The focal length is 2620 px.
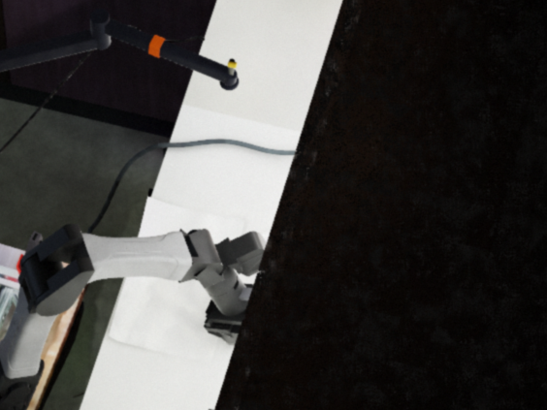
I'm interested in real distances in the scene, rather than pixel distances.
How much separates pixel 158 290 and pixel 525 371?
1.713 meters

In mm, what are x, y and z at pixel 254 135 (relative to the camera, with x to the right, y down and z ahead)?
(-33, -122, 4579)

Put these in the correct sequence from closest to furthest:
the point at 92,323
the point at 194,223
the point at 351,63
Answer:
the point at 351,63
the point at 194,223
the point at 92,323

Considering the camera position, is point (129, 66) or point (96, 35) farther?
point (129, 66)

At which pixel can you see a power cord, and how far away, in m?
(207, 141), 4.555 m

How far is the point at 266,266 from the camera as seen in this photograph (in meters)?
2.668

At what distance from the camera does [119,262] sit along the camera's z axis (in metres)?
4.034

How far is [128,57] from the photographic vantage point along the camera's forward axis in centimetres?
533.4

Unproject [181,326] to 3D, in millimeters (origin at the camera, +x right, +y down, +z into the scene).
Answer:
(-153, 202, 4373)

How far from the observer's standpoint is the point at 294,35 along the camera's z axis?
4694 mm

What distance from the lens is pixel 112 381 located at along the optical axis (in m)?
4.317

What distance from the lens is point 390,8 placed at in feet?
9.844

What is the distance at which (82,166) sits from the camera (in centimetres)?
555.6

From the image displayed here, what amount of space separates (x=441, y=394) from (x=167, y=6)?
2508 millimetres

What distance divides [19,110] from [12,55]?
1.345 metres

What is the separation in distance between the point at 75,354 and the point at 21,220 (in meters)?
0.340

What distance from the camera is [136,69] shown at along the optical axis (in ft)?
17.594

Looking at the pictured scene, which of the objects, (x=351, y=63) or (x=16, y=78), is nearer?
(x=351, y=63)
